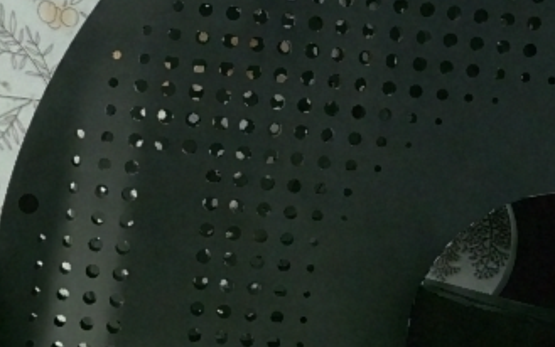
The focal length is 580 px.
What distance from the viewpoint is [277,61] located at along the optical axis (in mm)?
97

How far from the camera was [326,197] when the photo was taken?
10.2cm

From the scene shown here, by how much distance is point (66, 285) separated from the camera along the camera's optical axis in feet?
0.32

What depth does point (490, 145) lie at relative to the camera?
104mm

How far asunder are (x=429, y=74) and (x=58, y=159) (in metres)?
0.06

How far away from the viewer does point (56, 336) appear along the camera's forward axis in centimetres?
9.9

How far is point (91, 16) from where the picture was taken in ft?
0.30

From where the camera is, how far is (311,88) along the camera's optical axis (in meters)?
0.10

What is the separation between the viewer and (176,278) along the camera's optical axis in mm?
100

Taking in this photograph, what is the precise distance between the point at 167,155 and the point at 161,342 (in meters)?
0.03

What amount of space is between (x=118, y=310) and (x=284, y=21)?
3.67 inches

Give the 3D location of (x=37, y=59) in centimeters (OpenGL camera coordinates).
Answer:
(-10.5, 5.0, -24.0)

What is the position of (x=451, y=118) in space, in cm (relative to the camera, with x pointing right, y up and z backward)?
(2.9, 1.0, -10.2)

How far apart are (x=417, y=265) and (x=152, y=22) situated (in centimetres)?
6.2

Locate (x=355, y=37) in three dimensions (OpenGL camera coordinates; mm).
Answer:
(13, 23, -98)

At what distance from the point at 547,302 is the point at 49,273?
141 millimetres

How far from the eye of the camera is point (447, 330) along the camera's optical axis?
0.311ft
